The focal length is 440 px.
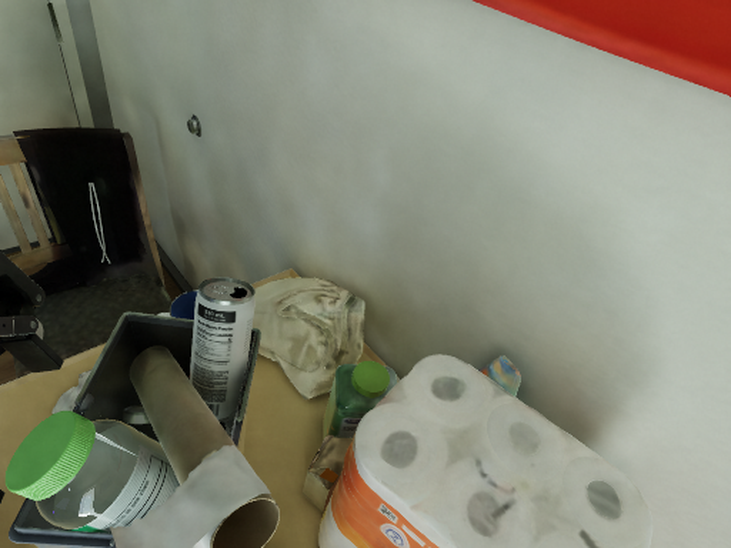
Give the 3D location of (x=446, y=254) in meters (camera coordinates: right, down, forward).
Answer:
(0.134, -0.032, 0.731)

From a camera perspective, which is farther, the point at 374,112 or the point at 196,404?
the point at 374,112

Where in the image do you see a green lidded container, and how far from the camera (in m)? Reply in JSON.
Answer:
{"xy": [37, 460], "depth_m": 0.311}

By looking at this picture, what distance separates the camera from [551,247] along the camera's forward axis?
0.586 meters

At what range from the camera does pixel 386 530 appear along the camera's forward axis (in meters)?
0.488

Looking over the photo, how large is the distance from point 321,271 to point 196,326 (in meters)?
0.617

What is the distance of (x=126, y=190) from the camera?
127.3cm

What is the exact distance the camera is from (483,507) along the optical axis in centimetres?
46.0

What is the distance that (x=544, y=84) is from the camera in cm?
52.2

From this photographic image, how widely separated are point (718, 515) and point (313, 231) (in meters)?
0.827

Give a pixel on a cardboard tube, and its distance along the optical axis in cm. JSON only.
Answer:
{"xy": [233, 508], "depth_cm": 27.7}

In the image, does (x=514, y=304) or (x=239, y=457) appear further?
(x=514, y=304)

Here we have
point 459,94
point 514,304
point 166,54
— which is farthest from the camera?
point 166,54

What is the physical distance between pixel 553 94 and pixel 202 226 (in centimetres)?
129.1

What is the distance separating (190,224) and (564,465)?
1.468 metres

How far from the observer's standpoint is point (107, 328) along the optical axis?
1.219 metres

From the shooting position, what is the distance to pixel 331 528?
59.1cm

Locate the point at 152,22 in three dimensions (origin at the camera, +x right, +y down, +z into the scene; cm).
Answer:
(-61.7, -72.8, 127.3)

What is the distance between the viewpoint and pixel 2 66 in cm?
155.1
